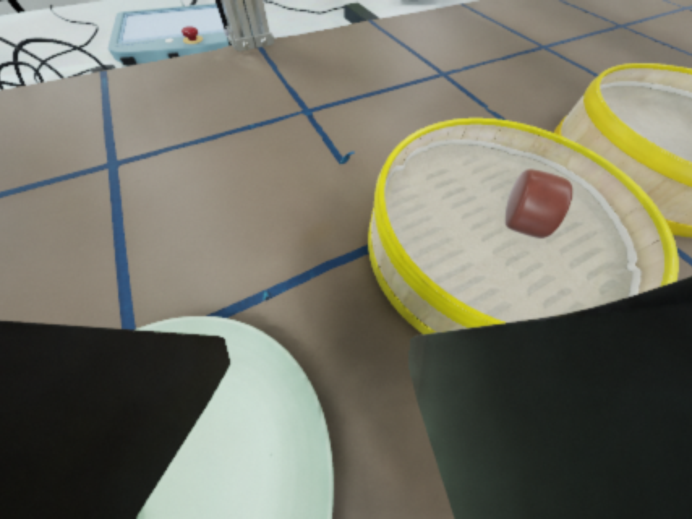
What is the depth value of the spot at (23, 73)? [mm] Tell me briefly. 573 millimetres.
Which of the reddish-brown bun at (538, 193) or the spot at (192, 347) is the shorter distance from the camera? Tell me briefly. Looks like the spot at (192, 347).
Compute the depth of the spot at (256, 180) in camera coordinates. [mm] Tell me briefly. 299 millimetres, roughly.
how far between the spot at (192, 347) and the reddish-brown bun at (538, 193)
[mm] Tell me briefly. About 247 millimetres.
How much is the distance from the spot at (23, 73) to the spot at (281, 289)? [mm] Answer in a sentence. My estimate is 832 millimetres.
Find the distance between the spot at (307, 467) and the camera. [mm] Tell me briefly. Approximately 158 millimetres.
